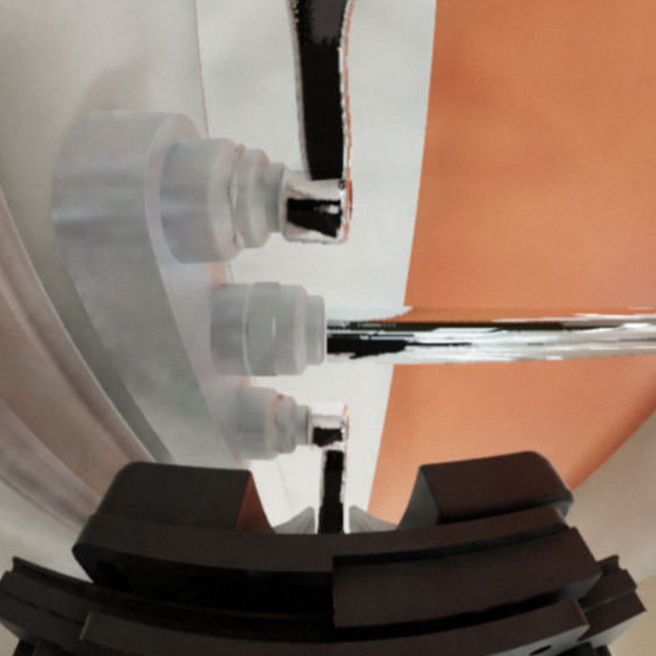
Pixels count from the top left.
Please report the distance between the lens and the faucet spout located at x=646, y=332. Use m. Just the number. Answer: 0.116
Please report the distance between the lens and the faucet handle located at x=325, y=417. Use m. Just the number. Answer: 0.152
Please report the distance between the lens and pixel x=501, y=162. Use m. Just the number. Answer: 0.181
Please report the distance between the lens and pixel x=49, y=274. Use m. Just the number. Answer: 0.070
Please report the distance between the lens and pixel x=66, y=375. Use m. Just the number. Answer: 0.072
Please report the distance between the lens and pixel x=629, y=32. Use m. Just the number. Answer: 0.116
